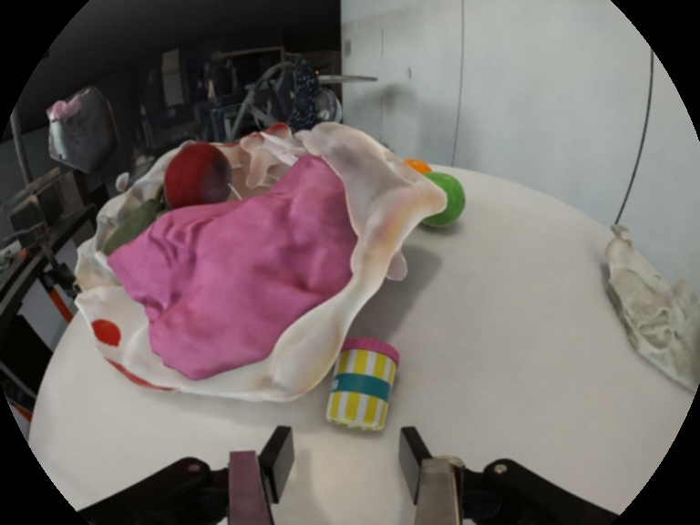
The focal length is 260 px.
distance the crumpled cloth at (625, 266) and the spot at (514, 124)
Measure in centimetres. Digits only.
103.8

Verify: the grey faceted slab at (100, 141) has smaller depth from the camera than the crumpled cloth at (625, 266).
no

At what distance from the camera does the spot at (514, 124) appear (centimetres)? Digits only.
89.4

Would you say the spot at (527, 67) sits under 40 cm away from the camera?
no

